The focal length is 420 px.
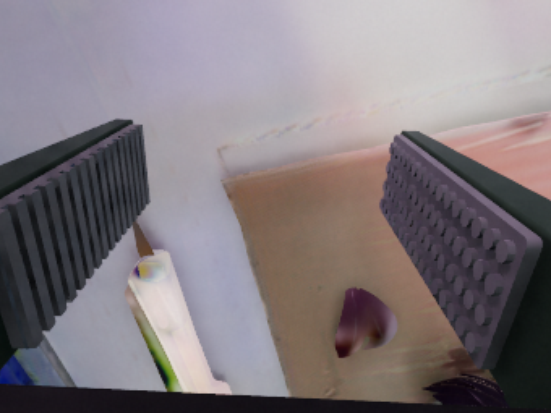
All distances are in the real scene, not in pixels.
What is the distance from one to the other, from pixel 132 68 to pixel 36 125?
0.058 m

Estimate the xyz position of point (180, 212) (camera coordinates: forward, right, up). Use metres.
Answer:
(0.228, -0.052, -0.005)

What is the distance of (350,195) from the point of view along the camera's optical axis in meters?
0.217

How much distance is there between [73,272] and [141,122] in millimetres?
150

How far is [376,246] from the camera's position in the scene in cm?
22.6

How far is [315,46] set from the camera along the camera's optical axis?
0.201 metres

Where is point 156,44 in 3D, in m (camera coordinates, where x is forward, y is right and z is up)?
(0.200, -0.055, 0.071)

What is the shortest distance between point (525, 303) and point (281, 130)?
169mm

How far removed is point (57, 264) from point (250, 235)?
16.0cm

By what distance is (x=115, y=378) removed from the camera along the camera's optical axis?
269 mm

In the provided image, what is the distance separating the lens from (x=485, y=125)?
0.205 m

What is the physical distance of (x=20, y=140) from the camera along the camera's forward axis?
0.704 feet

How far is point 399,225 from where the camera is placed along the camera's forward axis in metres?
0.103

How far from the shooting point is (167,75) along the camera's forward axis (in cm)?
20.5

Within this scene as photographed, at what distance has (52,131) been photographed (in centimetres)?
21.3

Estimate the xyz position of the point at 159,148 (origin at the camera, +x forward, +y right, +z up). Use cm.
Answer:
(21.6, -5.9, 2.8)

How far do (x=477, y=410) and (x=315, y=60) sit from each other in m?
0.194

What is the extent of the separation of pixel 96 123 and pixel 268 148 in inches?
3.39
